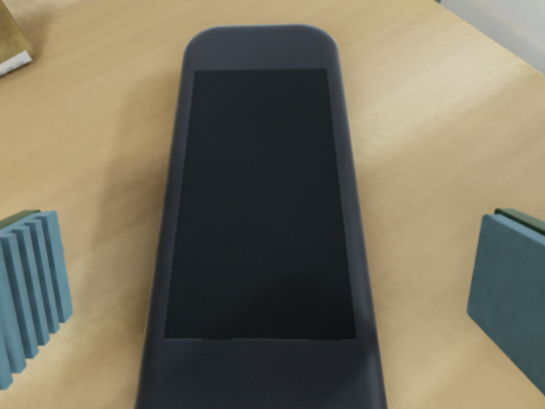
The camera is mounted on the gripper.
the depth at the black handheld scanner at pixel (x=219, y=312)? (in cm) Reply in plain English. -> Its depth is about 9.9 cm.
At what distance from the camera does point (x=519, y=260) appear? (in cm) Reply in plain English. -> 6.9 cm or so.
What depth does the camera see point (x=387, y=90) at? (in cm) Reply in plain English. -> Close to 17.3 cm.
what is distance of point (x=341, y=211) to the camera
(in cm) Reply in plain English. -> The camera is 11.4 cm from point (x=341, y=211).
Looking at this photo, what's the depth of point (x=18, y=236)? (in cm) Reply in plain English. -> About 6.7 cm from the camera.
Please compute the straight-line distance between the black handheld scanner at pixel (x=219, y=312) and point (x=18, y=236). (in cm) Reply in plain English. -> Estimated: 5.0 cm.
